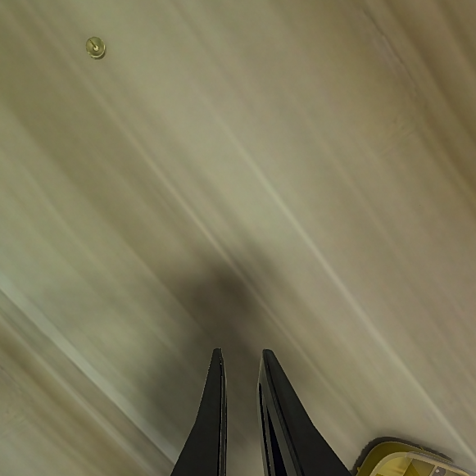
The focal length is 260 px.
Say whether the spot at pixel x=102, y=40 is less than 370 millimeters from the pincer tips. Yes
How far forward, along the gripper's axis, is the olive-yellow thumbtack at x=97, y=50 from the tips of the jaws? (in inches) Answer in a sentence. The fingertips would come level with the olive-yellow thumbtack at x=97, y=50 after a forward move of 4.5 inches.
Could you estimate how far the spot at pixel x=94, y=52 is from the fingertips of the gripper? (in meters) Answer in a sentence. The spot at pixel x=94, y=52 lies roughly 0.175 meters from the fingertips.
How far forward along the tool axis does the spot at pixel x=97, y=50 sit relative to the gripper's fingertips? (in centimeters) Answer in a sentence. Projected onto the approach axis, the distance from the fingertips to the spot at pixel x=97, y=50 comes to 11.4 centimeters.
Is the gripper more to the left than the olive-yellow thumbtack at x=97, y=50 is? No
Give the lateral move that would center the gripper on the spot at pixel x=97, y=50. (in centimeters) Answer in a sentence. In the left-right direction, the spot at pixel x=97, y=50 is displaced from the claw by 7.5 centimeters left.
